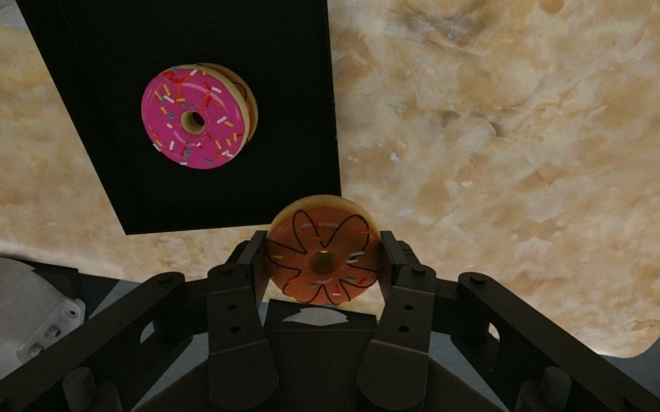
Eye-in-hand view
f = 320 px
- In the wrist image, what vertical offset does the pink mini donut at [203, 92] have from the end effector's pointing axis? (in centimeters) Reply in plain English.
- Nudge it 7.3 cm up.
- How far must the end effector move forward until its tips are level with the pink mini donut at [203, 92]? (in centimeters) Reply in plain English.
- Approx. 2.9 cm.
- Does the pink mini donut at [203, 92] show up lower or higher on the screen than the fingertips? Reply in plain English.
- The pink mini donut at [203, 92] is higher in the image.
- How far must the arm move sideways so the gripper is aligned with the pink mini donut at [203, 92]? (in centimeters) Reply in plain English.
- Around 6.0 cm to the left.
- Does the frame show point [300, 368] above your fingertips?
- No.
